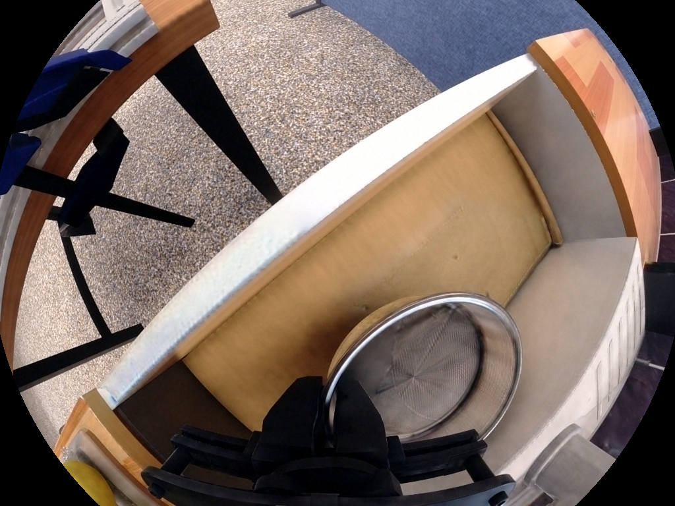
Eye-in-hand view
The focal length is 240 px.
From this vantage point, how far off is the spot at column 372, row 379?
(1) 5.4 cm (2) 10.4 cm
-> 2
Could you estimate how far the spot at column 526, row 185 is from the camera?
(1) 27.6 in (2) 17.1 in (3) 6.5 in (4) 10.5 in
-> 3
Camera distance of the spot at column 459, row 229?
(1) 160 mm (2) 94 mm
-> 1
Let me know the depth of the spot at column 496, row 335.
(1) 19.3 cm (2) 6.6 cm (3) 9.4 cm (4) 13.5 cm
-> 3
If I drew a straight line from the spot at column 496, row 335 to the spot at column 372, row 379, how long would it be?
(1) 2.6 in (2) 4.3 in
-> 1
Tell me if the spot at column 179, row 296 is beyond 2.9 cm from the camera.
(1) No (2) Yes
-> 2
